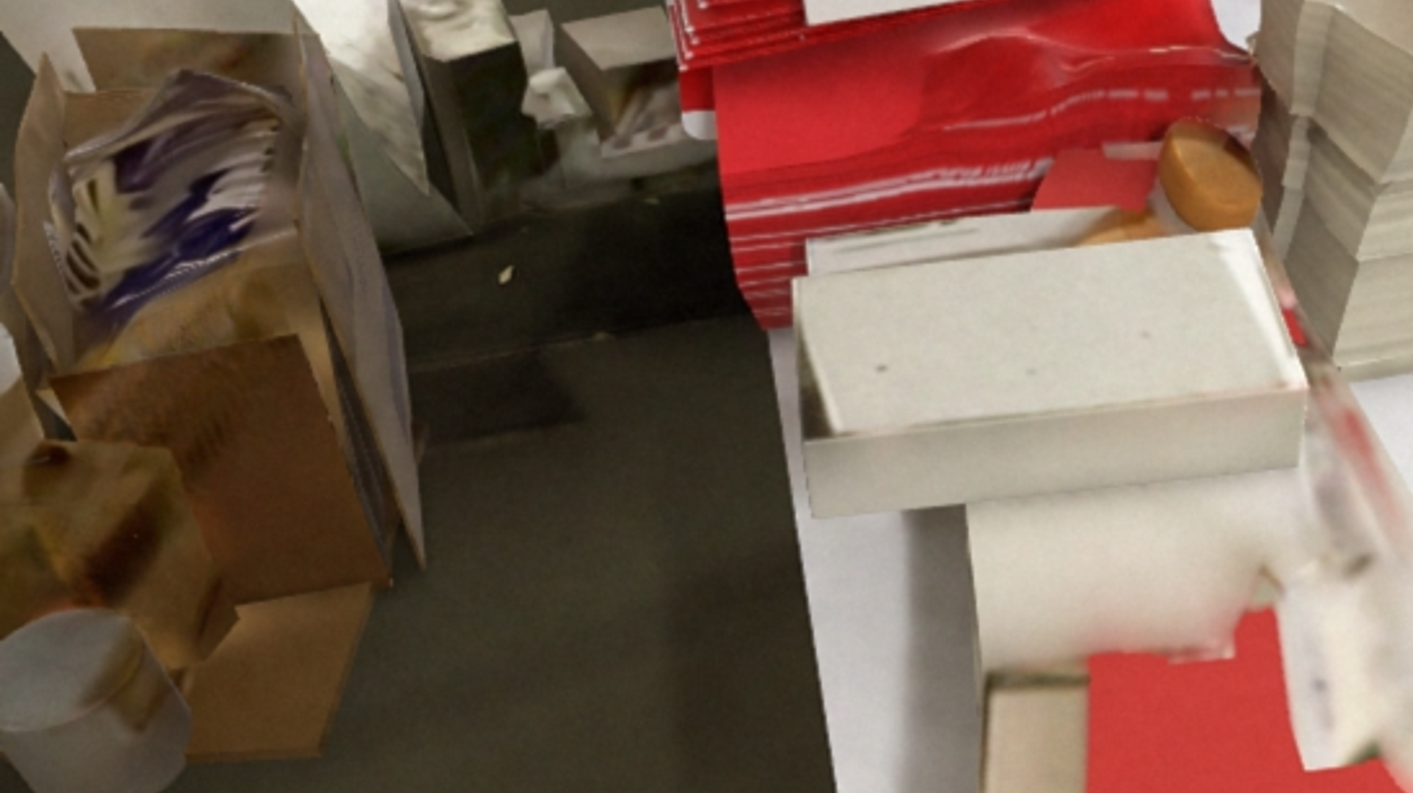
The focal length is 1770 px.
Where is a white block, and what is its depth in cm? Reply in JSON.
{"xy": [869, 362], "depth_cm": 82.6}
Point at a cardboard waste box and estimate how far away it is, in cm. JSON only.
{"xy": [145, 264], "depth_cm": 193.6}
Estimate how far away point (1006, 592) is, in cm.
78.5
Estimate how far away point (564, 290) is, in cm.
249.4
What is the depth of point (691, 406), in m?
2.30
